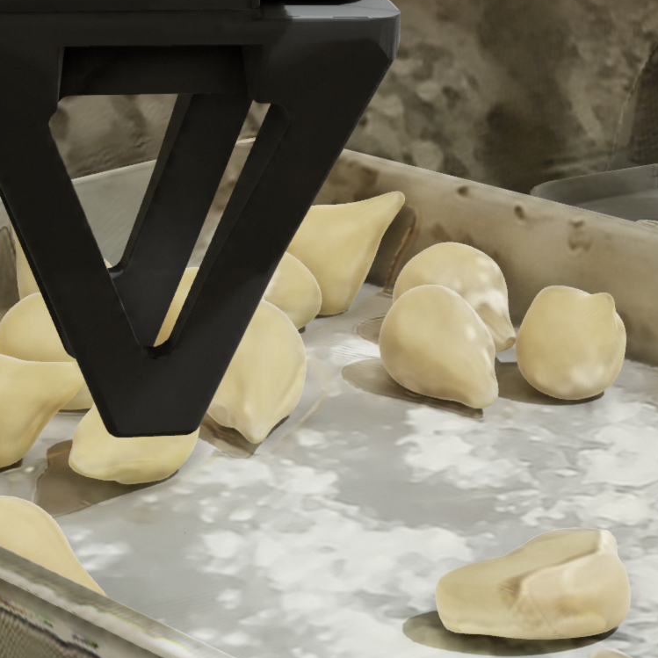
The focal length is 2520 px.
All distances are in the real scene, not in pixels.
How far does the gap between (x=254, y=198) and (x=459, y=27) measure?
48.0 cm

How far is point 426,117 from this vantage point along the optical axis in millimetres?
855

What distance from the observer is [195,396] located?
0.40 m

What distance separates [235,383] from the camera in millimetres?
656

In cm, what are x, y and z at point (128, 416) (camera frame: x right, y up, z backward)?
(-3.2, -1.4, -40.2)

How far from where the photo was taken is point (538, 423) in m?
0.68

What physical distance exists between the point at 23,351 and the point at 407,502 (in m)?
0.12

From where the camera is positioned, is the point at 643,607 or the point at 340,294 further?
the point at 340,294

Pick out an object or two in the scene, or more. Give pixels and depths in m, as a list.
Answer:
- teardrop pastry (443, 323): 0.688 m

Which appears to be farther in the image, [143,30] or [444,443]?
[444,443]

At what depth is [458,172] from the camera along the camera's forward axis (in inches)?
34.33

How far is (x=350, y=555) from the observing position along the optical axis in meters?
0.59

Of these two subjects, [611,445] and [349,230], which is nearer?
[611,445]

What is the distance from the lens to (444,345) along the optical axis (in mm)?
686

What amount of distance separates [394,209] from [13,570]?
28.7 cm

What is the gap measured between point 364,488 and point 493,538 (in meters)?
0.04

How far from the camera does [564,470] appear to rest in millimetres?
649

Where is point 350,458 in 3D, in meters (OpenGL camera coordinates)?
(0.006, -0.033, -0.653)
